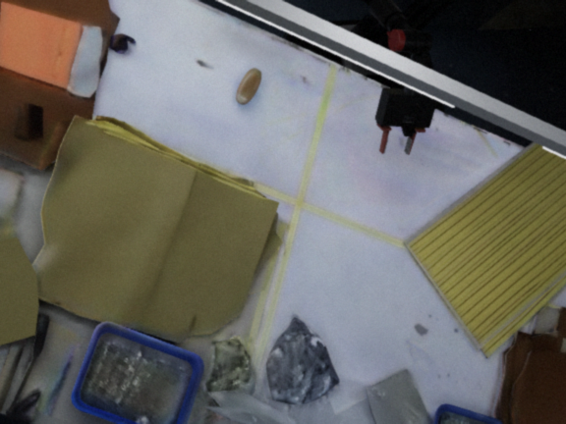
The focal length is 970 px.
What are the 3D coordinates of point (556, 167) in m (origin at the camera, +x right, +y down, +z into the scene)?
(0.838, -0.137, 3.008)

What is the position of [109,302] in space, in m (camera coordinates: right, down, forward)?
(-0.421, 0.221, 2.343)

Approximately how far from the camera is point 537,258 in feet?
9.474

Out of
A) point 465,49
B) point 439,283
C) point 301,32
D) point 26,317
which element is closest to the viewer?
point 301,32

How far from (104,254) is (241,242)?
1.191 ft

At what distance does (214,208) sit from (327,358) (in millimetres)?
489

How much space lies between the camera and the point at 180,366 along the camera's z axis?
238.7 centimetres

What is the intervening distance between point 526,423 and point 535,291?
0.396 m

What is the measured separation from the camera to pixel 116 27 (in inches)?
101.42

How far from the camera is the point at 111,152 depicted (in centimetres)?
243.5

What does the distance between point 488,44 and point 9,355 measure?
2.552 meters

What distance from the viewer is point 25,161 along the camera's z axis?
2.363 meters

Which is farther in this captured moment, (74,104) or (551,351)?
(551,351)

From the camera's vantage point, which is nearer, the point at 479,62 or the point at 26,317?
the point at 26,317

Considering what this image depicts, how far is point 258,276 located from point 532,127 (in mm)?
977

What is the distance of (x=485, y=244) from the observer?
9.291 feet

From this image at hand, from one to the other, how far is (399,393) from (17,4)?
56.31 inches

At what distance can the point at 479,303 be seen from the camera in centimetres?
276.9

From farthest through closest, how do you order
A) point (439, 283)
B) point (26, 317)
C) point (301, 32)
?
point (439, 283)
point (26, 317)
point (301, 32)

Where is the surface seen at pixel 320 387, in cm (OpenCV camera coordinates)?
(9.7, 45.1, 249.9)

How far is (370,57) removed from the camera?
169.1 centimetres

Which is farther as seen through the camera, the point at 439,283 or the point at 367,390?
the point at 439,283

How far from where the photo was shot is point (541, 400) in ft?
8.858
